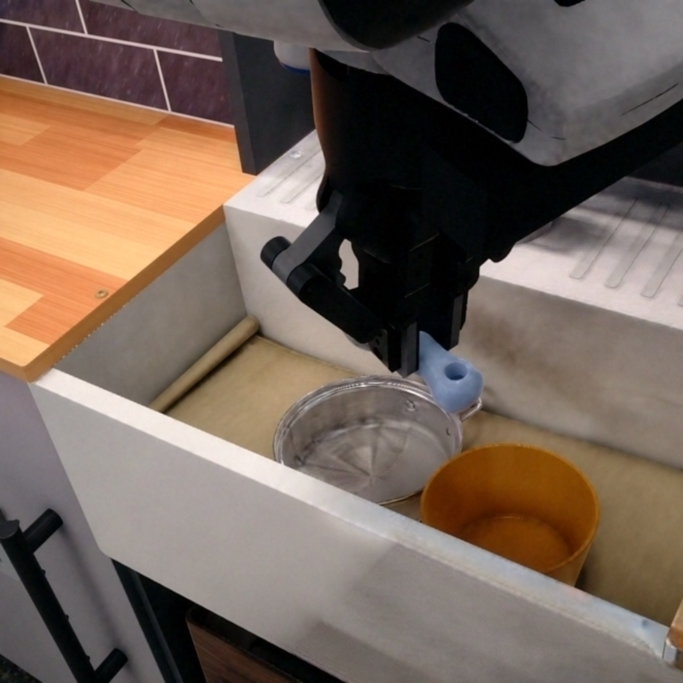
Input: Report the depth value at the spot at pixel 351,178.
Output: 12.3 inches
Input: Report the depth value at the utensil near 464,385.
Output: 15.8 inches
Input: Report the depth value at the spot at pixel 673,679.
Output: 13.2 inches
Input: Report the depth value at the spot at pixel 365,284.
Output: 15.1 inches
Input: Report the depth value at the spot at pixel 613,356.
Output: 18.8 inches
